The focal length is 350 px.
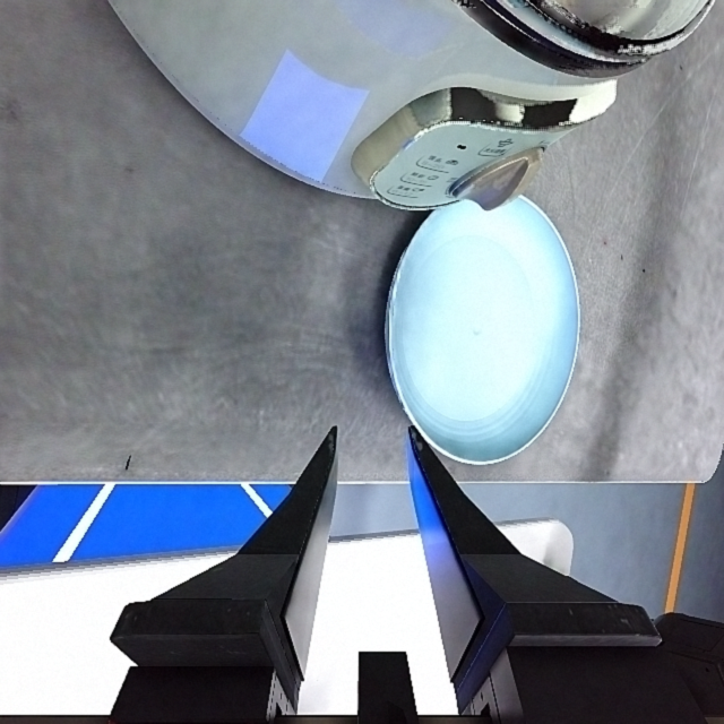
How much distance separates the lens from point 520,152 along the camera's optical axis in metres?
0.140

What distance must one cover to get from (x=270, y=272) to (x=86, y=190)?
8.6cm

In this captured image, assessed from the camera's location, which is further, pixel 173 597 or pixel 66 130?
pixel 66 130

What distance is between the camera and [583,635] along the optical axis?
61mm

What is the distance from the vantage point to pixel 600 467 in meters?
0.394

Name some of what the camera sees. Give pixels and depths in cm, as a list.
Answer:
- blue plate [492, 339]: 28.6 cm

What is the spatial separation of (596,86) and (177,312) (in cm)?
19.6

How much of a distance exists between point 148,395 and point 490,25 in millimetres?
190

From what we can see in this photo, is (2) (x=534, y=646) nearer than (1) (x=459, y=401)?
Yes

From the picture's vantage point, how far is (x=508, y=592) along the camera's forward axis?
0.225 feet

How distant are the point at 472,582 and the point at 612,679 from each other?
27mm

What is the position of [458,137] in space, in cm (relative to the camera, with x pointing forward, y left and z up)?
(12.1, -3.3, 7.7)

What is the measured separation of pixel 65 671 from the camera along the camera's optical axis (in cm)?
16.5

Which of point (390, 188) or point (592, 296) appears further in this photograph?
point (592, 296)

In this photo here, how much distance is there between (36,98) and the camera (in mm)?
146

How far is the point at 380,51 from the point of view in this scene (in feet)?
0.325

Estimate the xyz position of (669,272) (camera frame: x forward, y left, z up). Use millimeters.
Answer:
(438, -380, 111)

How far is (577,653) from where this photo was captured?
0.208 ft
